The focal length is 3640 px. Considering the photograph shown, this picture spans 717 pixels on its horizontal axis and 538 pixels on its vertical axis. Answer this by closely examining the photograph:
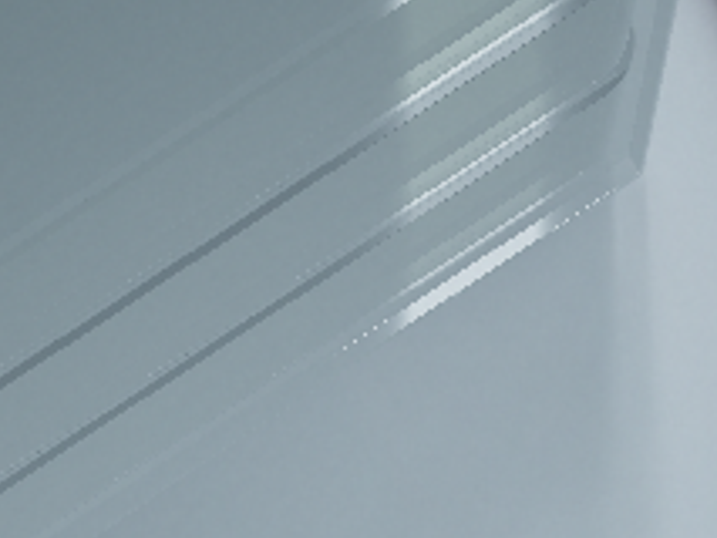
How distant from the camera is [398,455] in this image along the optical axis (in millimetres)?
531

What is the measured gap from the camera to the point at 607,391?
53.2 cm

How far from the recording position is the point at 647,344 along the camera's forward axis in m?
0.533

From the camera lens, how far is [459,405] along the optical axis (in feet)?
1.746

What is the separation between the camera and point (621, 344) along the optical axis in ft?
1.750

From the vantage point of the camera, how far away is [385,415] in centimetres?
53.2
